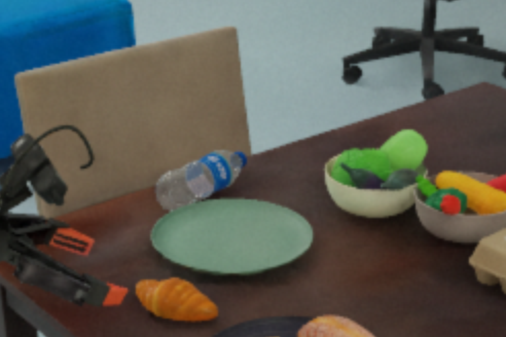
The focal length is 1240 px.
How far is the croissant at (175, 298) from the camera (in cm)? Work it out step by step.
Actual size ≈ 10.8 cm
Edges: (140, 298), (209, 298)
Apparent size = 209 - 140 = 69 px
Distance = focal length × actual size / apparent size = 1240 × 10.8 / 69 = 194.1 cm
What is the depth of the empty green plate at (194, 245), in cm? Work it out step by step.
Actual size ≈ 26.0 cm
Edges: (152, 237), (312, 237)
Apparent size = 312 - 152 = 160 px
Distance = focal length × actual size / apparent size = 1240 × 26.0 / 160 = 201.5 cm
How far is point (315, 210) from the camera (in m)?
2.138
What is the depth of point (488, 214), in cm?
193.0
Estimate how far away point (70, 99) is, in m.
2.536
